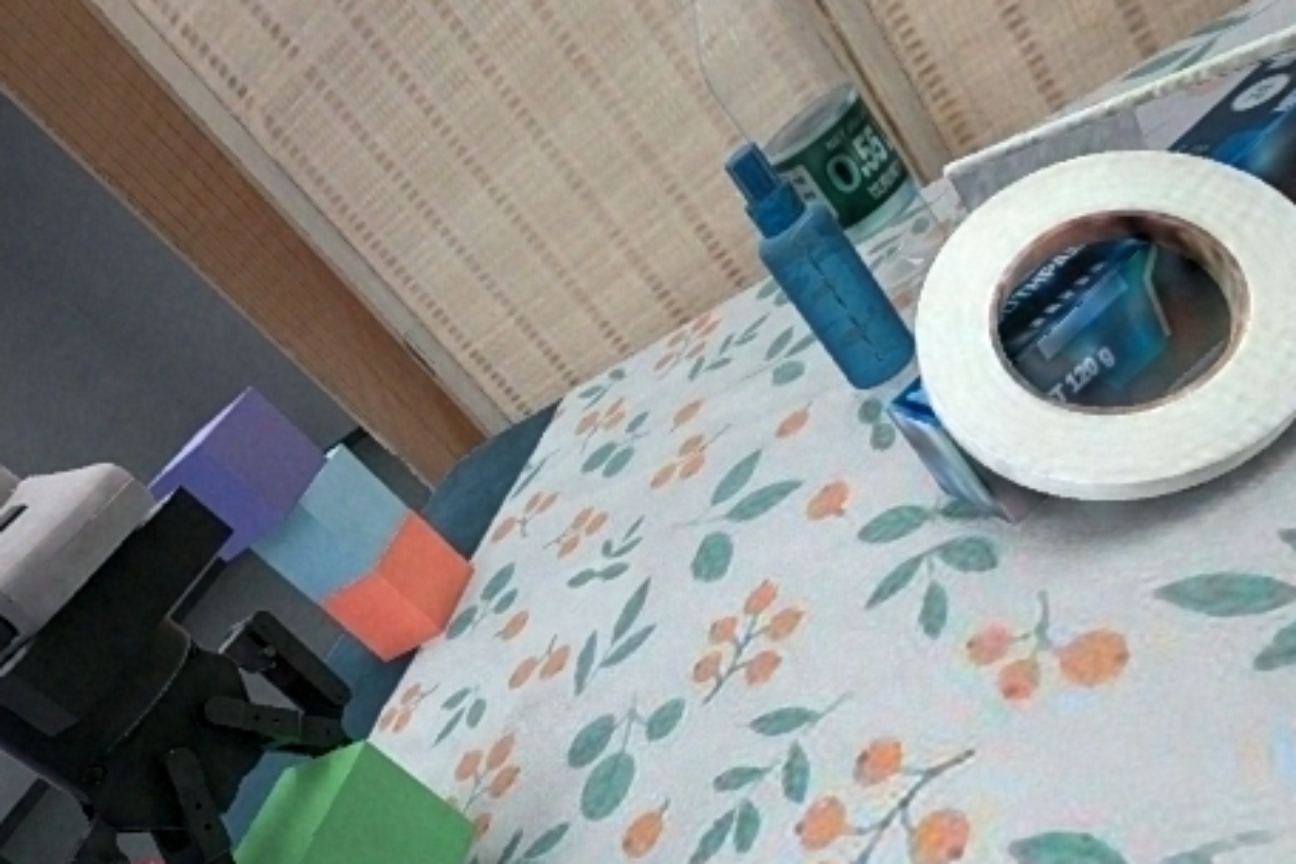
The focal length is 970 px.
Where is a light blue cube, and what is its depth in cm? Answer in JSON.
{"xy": [319, 549], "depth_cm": 67.9}
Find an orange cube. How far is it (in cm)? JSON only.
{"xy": [393, 626], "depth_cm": 71.9}
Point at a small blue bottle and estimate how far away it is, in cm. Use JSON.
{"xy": [819, 254], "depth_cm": 49.3}
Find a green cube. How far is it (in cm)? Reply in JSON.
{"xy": [348, 834], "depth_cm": 40.4}
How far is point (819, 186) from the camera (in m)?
0.56
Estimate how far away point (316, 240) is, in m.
0.96
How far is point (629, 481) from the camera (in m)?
0.68
